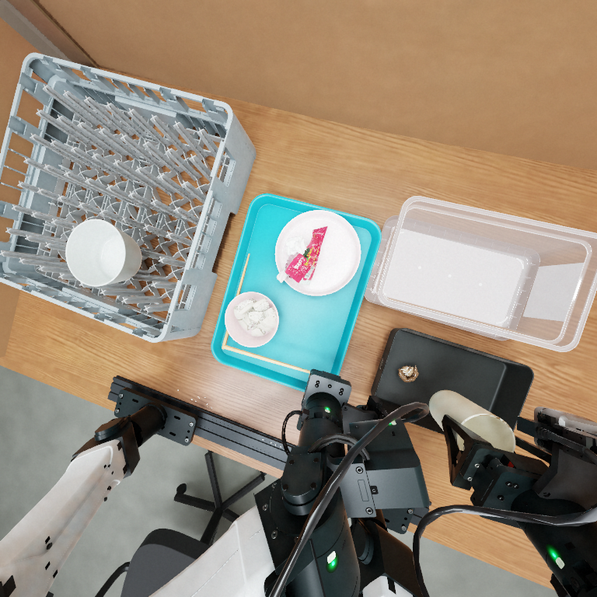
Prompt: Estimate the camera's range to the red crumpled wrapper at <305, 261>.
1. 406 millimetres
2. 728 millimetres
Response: 1

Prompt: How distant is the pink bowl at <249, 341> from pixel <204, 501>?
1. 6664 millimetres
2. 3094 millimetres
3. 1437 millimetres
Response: 3

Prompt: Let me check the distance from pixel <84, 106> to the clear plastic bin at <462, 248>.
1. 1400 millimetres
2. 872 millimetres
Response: 2

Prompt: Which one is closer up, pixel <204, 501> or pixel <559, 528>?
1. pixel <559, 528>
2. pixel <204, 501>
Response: 1

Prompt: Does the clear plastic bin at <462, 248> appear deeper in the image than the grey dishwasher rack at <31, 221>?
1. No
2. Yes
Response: 1

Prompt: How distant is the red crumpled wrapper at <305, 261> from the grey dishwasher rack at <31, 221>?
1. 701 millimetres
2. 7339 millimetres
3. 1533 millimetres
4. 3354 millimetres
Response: 1

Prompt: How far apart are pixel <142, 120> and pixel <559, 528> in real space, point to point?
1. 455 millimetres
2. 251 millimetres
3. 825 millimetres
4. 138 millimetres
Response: 3

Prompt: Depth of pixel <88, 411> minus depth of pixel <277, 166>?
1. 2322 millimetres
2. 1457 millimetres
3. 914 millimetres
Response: 3

